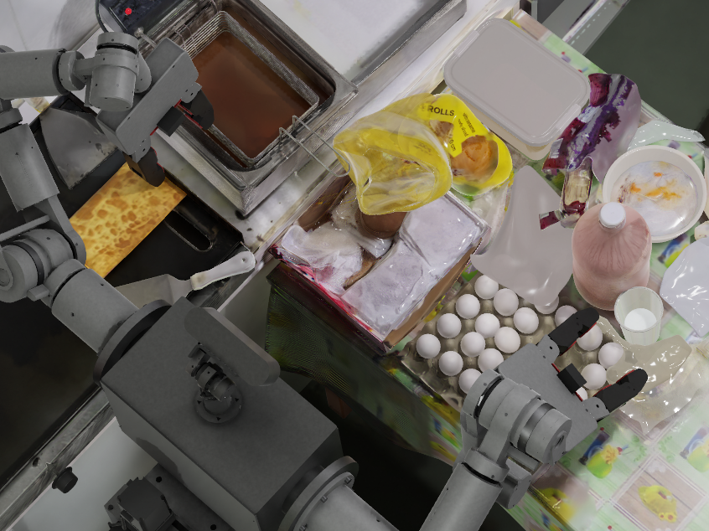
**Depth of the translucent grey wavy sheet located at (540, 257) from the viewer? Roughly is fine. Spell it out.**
Four hundred forty-one centimetres.

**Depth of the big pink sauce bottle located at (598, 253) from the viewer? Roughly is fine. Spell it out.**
Four hundred twenty-two centimetres.

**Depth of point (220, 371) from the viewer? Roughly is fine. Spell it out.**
Three hundred sixty-eight centimetres.

